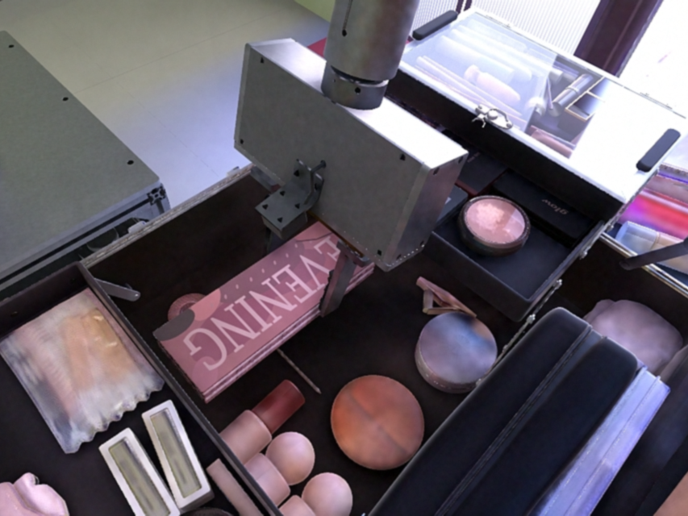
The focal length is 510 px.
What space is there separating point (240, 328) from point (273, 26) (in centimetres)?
165.2

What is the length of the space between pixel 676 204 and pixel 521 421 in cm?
46.7

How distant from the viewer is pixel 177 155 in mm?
1384

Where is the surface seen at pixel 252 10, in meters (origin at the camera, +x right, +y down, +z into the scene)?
(-0.330, -0.898, 1.847)

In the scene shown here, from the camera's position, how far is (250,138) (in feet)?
1.255

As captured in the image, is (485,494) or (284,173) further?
(284,173)

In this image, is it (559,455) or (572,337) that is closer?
(559,455)

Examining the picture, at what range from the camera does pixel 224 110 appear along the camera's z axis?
59.36 inches

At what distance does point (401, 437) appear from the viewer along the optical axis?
424 mm

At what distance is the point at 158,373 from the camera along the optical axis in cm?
36.1

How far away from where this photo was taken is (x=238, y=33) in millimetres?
1752

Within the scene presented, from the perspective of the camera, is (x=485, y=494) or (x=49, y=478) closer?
(x=485, y=494)

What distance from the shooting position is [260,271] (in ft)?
1.416

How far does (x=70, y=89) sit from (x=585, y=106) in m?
1.515

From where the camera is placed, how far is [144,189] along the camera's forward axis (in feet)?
2.437

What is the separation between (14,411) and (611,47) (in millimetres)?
1516

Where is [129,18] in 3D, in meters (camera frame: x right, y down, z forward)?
(-0.742, -0.827, 1.763)
